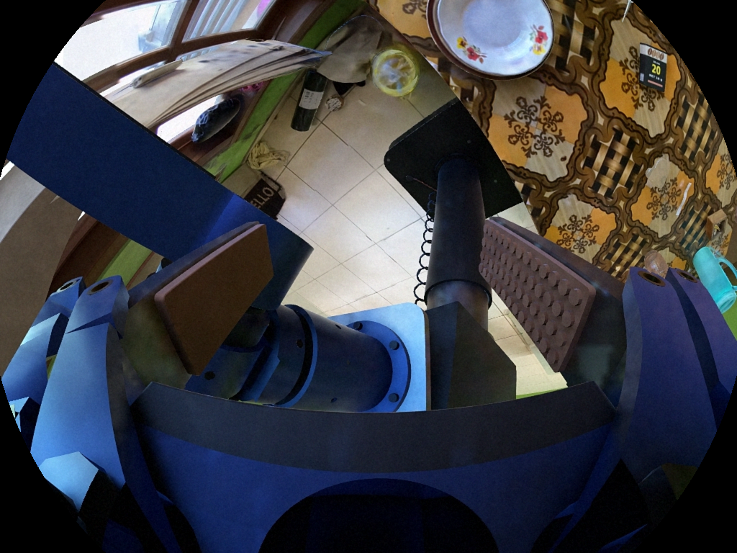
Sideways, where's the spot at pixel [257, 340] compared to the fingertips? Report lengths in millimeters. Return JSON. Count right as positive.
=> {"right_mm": -72}
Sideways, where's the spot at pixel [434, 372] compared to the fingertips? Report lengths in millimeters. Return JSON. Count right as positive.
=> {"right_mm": 82}
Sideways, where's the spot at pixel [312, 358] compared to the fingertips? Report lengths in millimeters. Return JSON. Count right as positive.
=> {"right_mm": -46}
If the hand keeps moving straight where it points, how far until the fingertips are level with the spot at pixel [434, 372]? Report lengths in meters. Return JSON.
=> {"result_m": 0.150}
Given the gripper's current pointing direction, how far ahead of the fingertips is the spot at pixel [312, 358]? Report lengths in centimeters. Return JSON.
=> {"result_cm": 4.8}
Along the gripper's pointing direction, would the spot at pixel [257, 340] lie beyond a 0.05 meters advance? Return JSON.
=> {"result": false}
